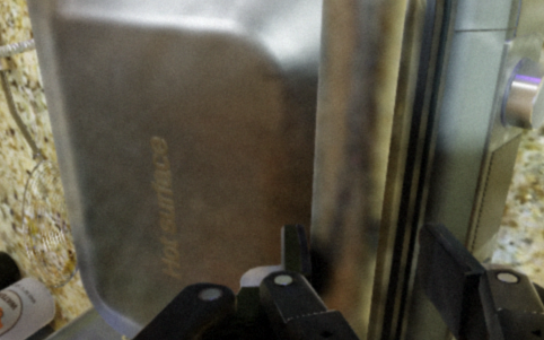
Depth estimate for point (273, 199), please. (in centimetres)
approx. 21.8cm
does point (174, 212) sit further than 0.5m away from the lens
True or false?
false
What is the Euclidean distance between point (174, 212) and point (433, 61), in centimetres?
approx. 14.3cm
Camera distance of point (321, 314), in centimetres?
approx. 9.9cm
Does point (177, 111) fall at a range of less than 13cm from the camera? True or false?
false
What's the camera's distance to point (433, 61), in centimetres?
approx. 20.8cm
